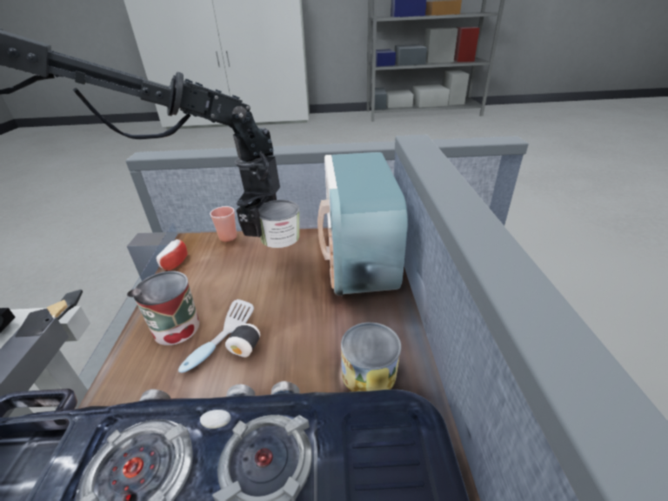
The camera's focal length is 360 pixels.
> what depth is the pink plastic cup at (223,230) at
25.4 inches
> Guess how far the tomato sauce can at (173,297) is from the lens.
16.8 inches
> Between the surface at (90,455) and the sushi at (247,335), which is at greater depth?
The sushi at (247,335)
